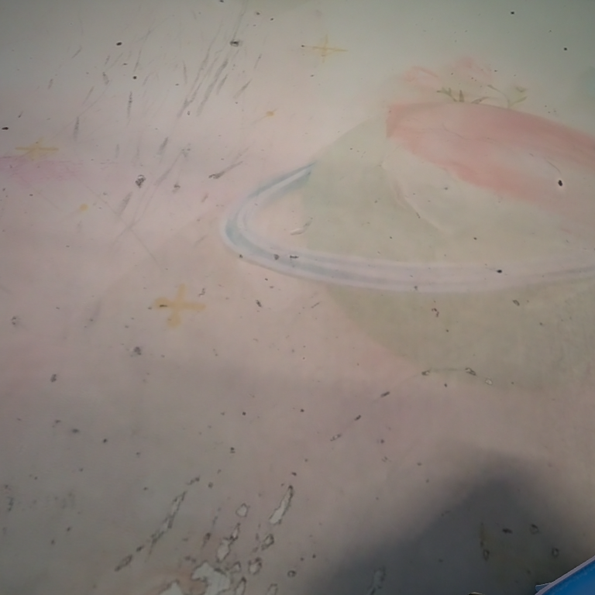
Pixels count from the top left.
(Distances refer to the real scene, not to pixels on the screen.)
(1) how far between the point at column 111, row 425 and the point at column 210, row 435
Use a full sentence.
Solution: The real-world distance between the point at column 111, row 425 and the point at column 210, row 435 is approximately 43 millimetres.
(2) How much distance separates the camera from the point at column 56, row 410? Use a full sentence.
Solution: The point at column 56, row 410 appears at a camera distance of 237 millimetres.
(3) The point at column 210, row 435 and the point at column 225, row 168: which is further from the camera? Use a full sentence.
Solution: When the point at column 210, row 435 and the point at column 225, row 168 are compared by camera distance, the farther is the point at column 225, row 168.
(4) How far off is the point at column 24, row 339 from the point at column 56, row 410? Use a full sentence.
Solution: The 3D distance between the point at column 56, row 410 and the point at column 24, row 339 comes to 40 millimetres.
